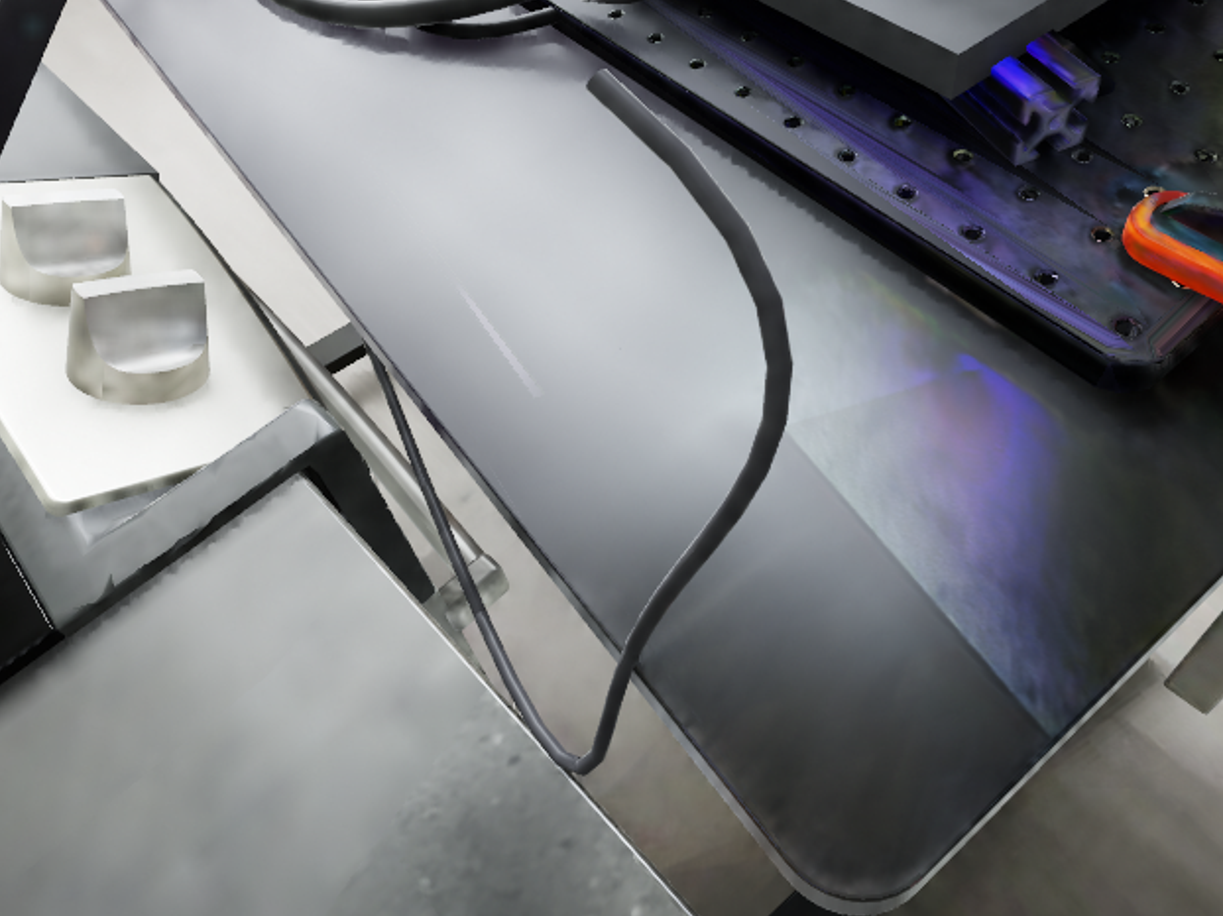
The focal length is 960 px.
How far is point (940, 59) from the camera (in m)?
0.284
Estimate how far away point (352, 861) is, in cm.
23.6
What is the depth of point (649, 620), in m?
0.200
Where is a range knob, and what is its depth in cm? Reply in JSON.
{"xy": [95, 240], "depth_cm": 40.0}
